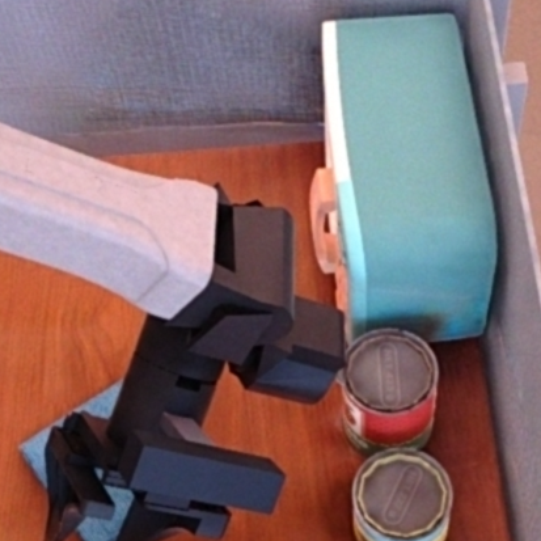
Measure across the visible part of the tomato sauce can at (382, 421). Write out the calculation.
Physical size ≈ 6.3 cm
Edge pixels: (343, 421), (432, 423)
Size in pixels = √((432 − 343)² + (423 − 421)²) = 89 px
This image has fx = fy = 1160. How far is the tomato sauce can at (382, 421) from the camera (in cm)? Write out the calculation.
Distance = focal length × physical size / size in pixels = 1160 × 6.3 / 89 = 82.1 cm
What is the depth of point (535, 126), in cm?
189.5
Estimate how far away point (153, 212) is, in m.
0.61
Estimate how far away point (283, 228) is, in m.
0.66
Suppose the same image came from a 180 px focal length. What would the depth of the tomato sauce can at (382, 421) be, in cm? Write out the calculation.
Distance = focal length × physical size / size in pixels = 180 × 6.3 / 89 = 12.7 cm
